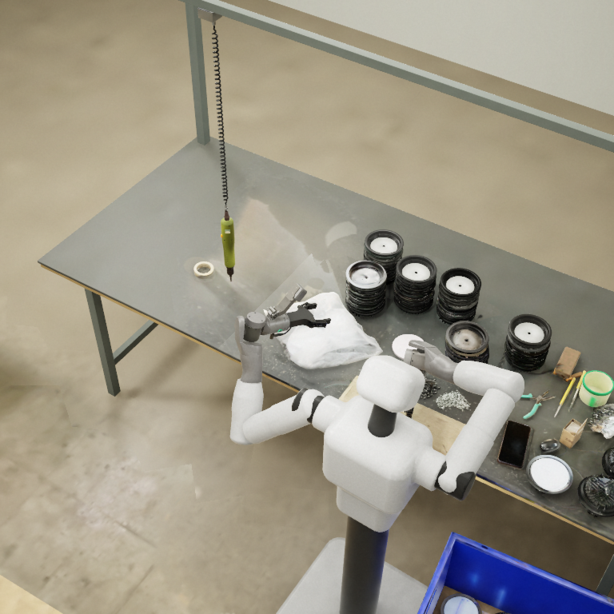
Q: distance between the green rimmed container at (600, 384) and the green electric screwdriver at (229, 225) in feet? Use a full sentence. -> From the green rimmed container at (600, 384) to the green electric screwdriver at (229, 225) it is 4.3 ft.
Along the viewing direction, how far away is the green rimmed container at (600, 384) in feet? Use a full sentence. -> The estimated depth of the green rimmed container at (600, 384) from the camera is 9.8 ft.
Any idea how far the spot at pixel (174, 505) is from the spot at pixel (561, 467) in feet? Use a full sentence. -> Taking depth into account, the spot at pixel (174, 505) and the spot at pixel (561, 467) are 5.5 ft apart.
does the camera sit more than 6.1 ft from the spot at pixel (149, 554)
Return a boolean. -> true
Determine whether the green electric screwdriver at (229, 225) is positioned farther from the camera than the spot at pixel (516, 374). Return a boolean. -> true
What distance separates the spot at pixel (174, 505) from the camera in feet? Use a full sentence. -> From the lens, the spot at pixel (174, 505) is about 12.3 ft away.
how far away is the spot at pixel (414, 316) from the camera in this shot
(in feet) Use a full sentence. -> Looking through the camera, the spot at pixel (414, 316) is about 10.6 ft away.
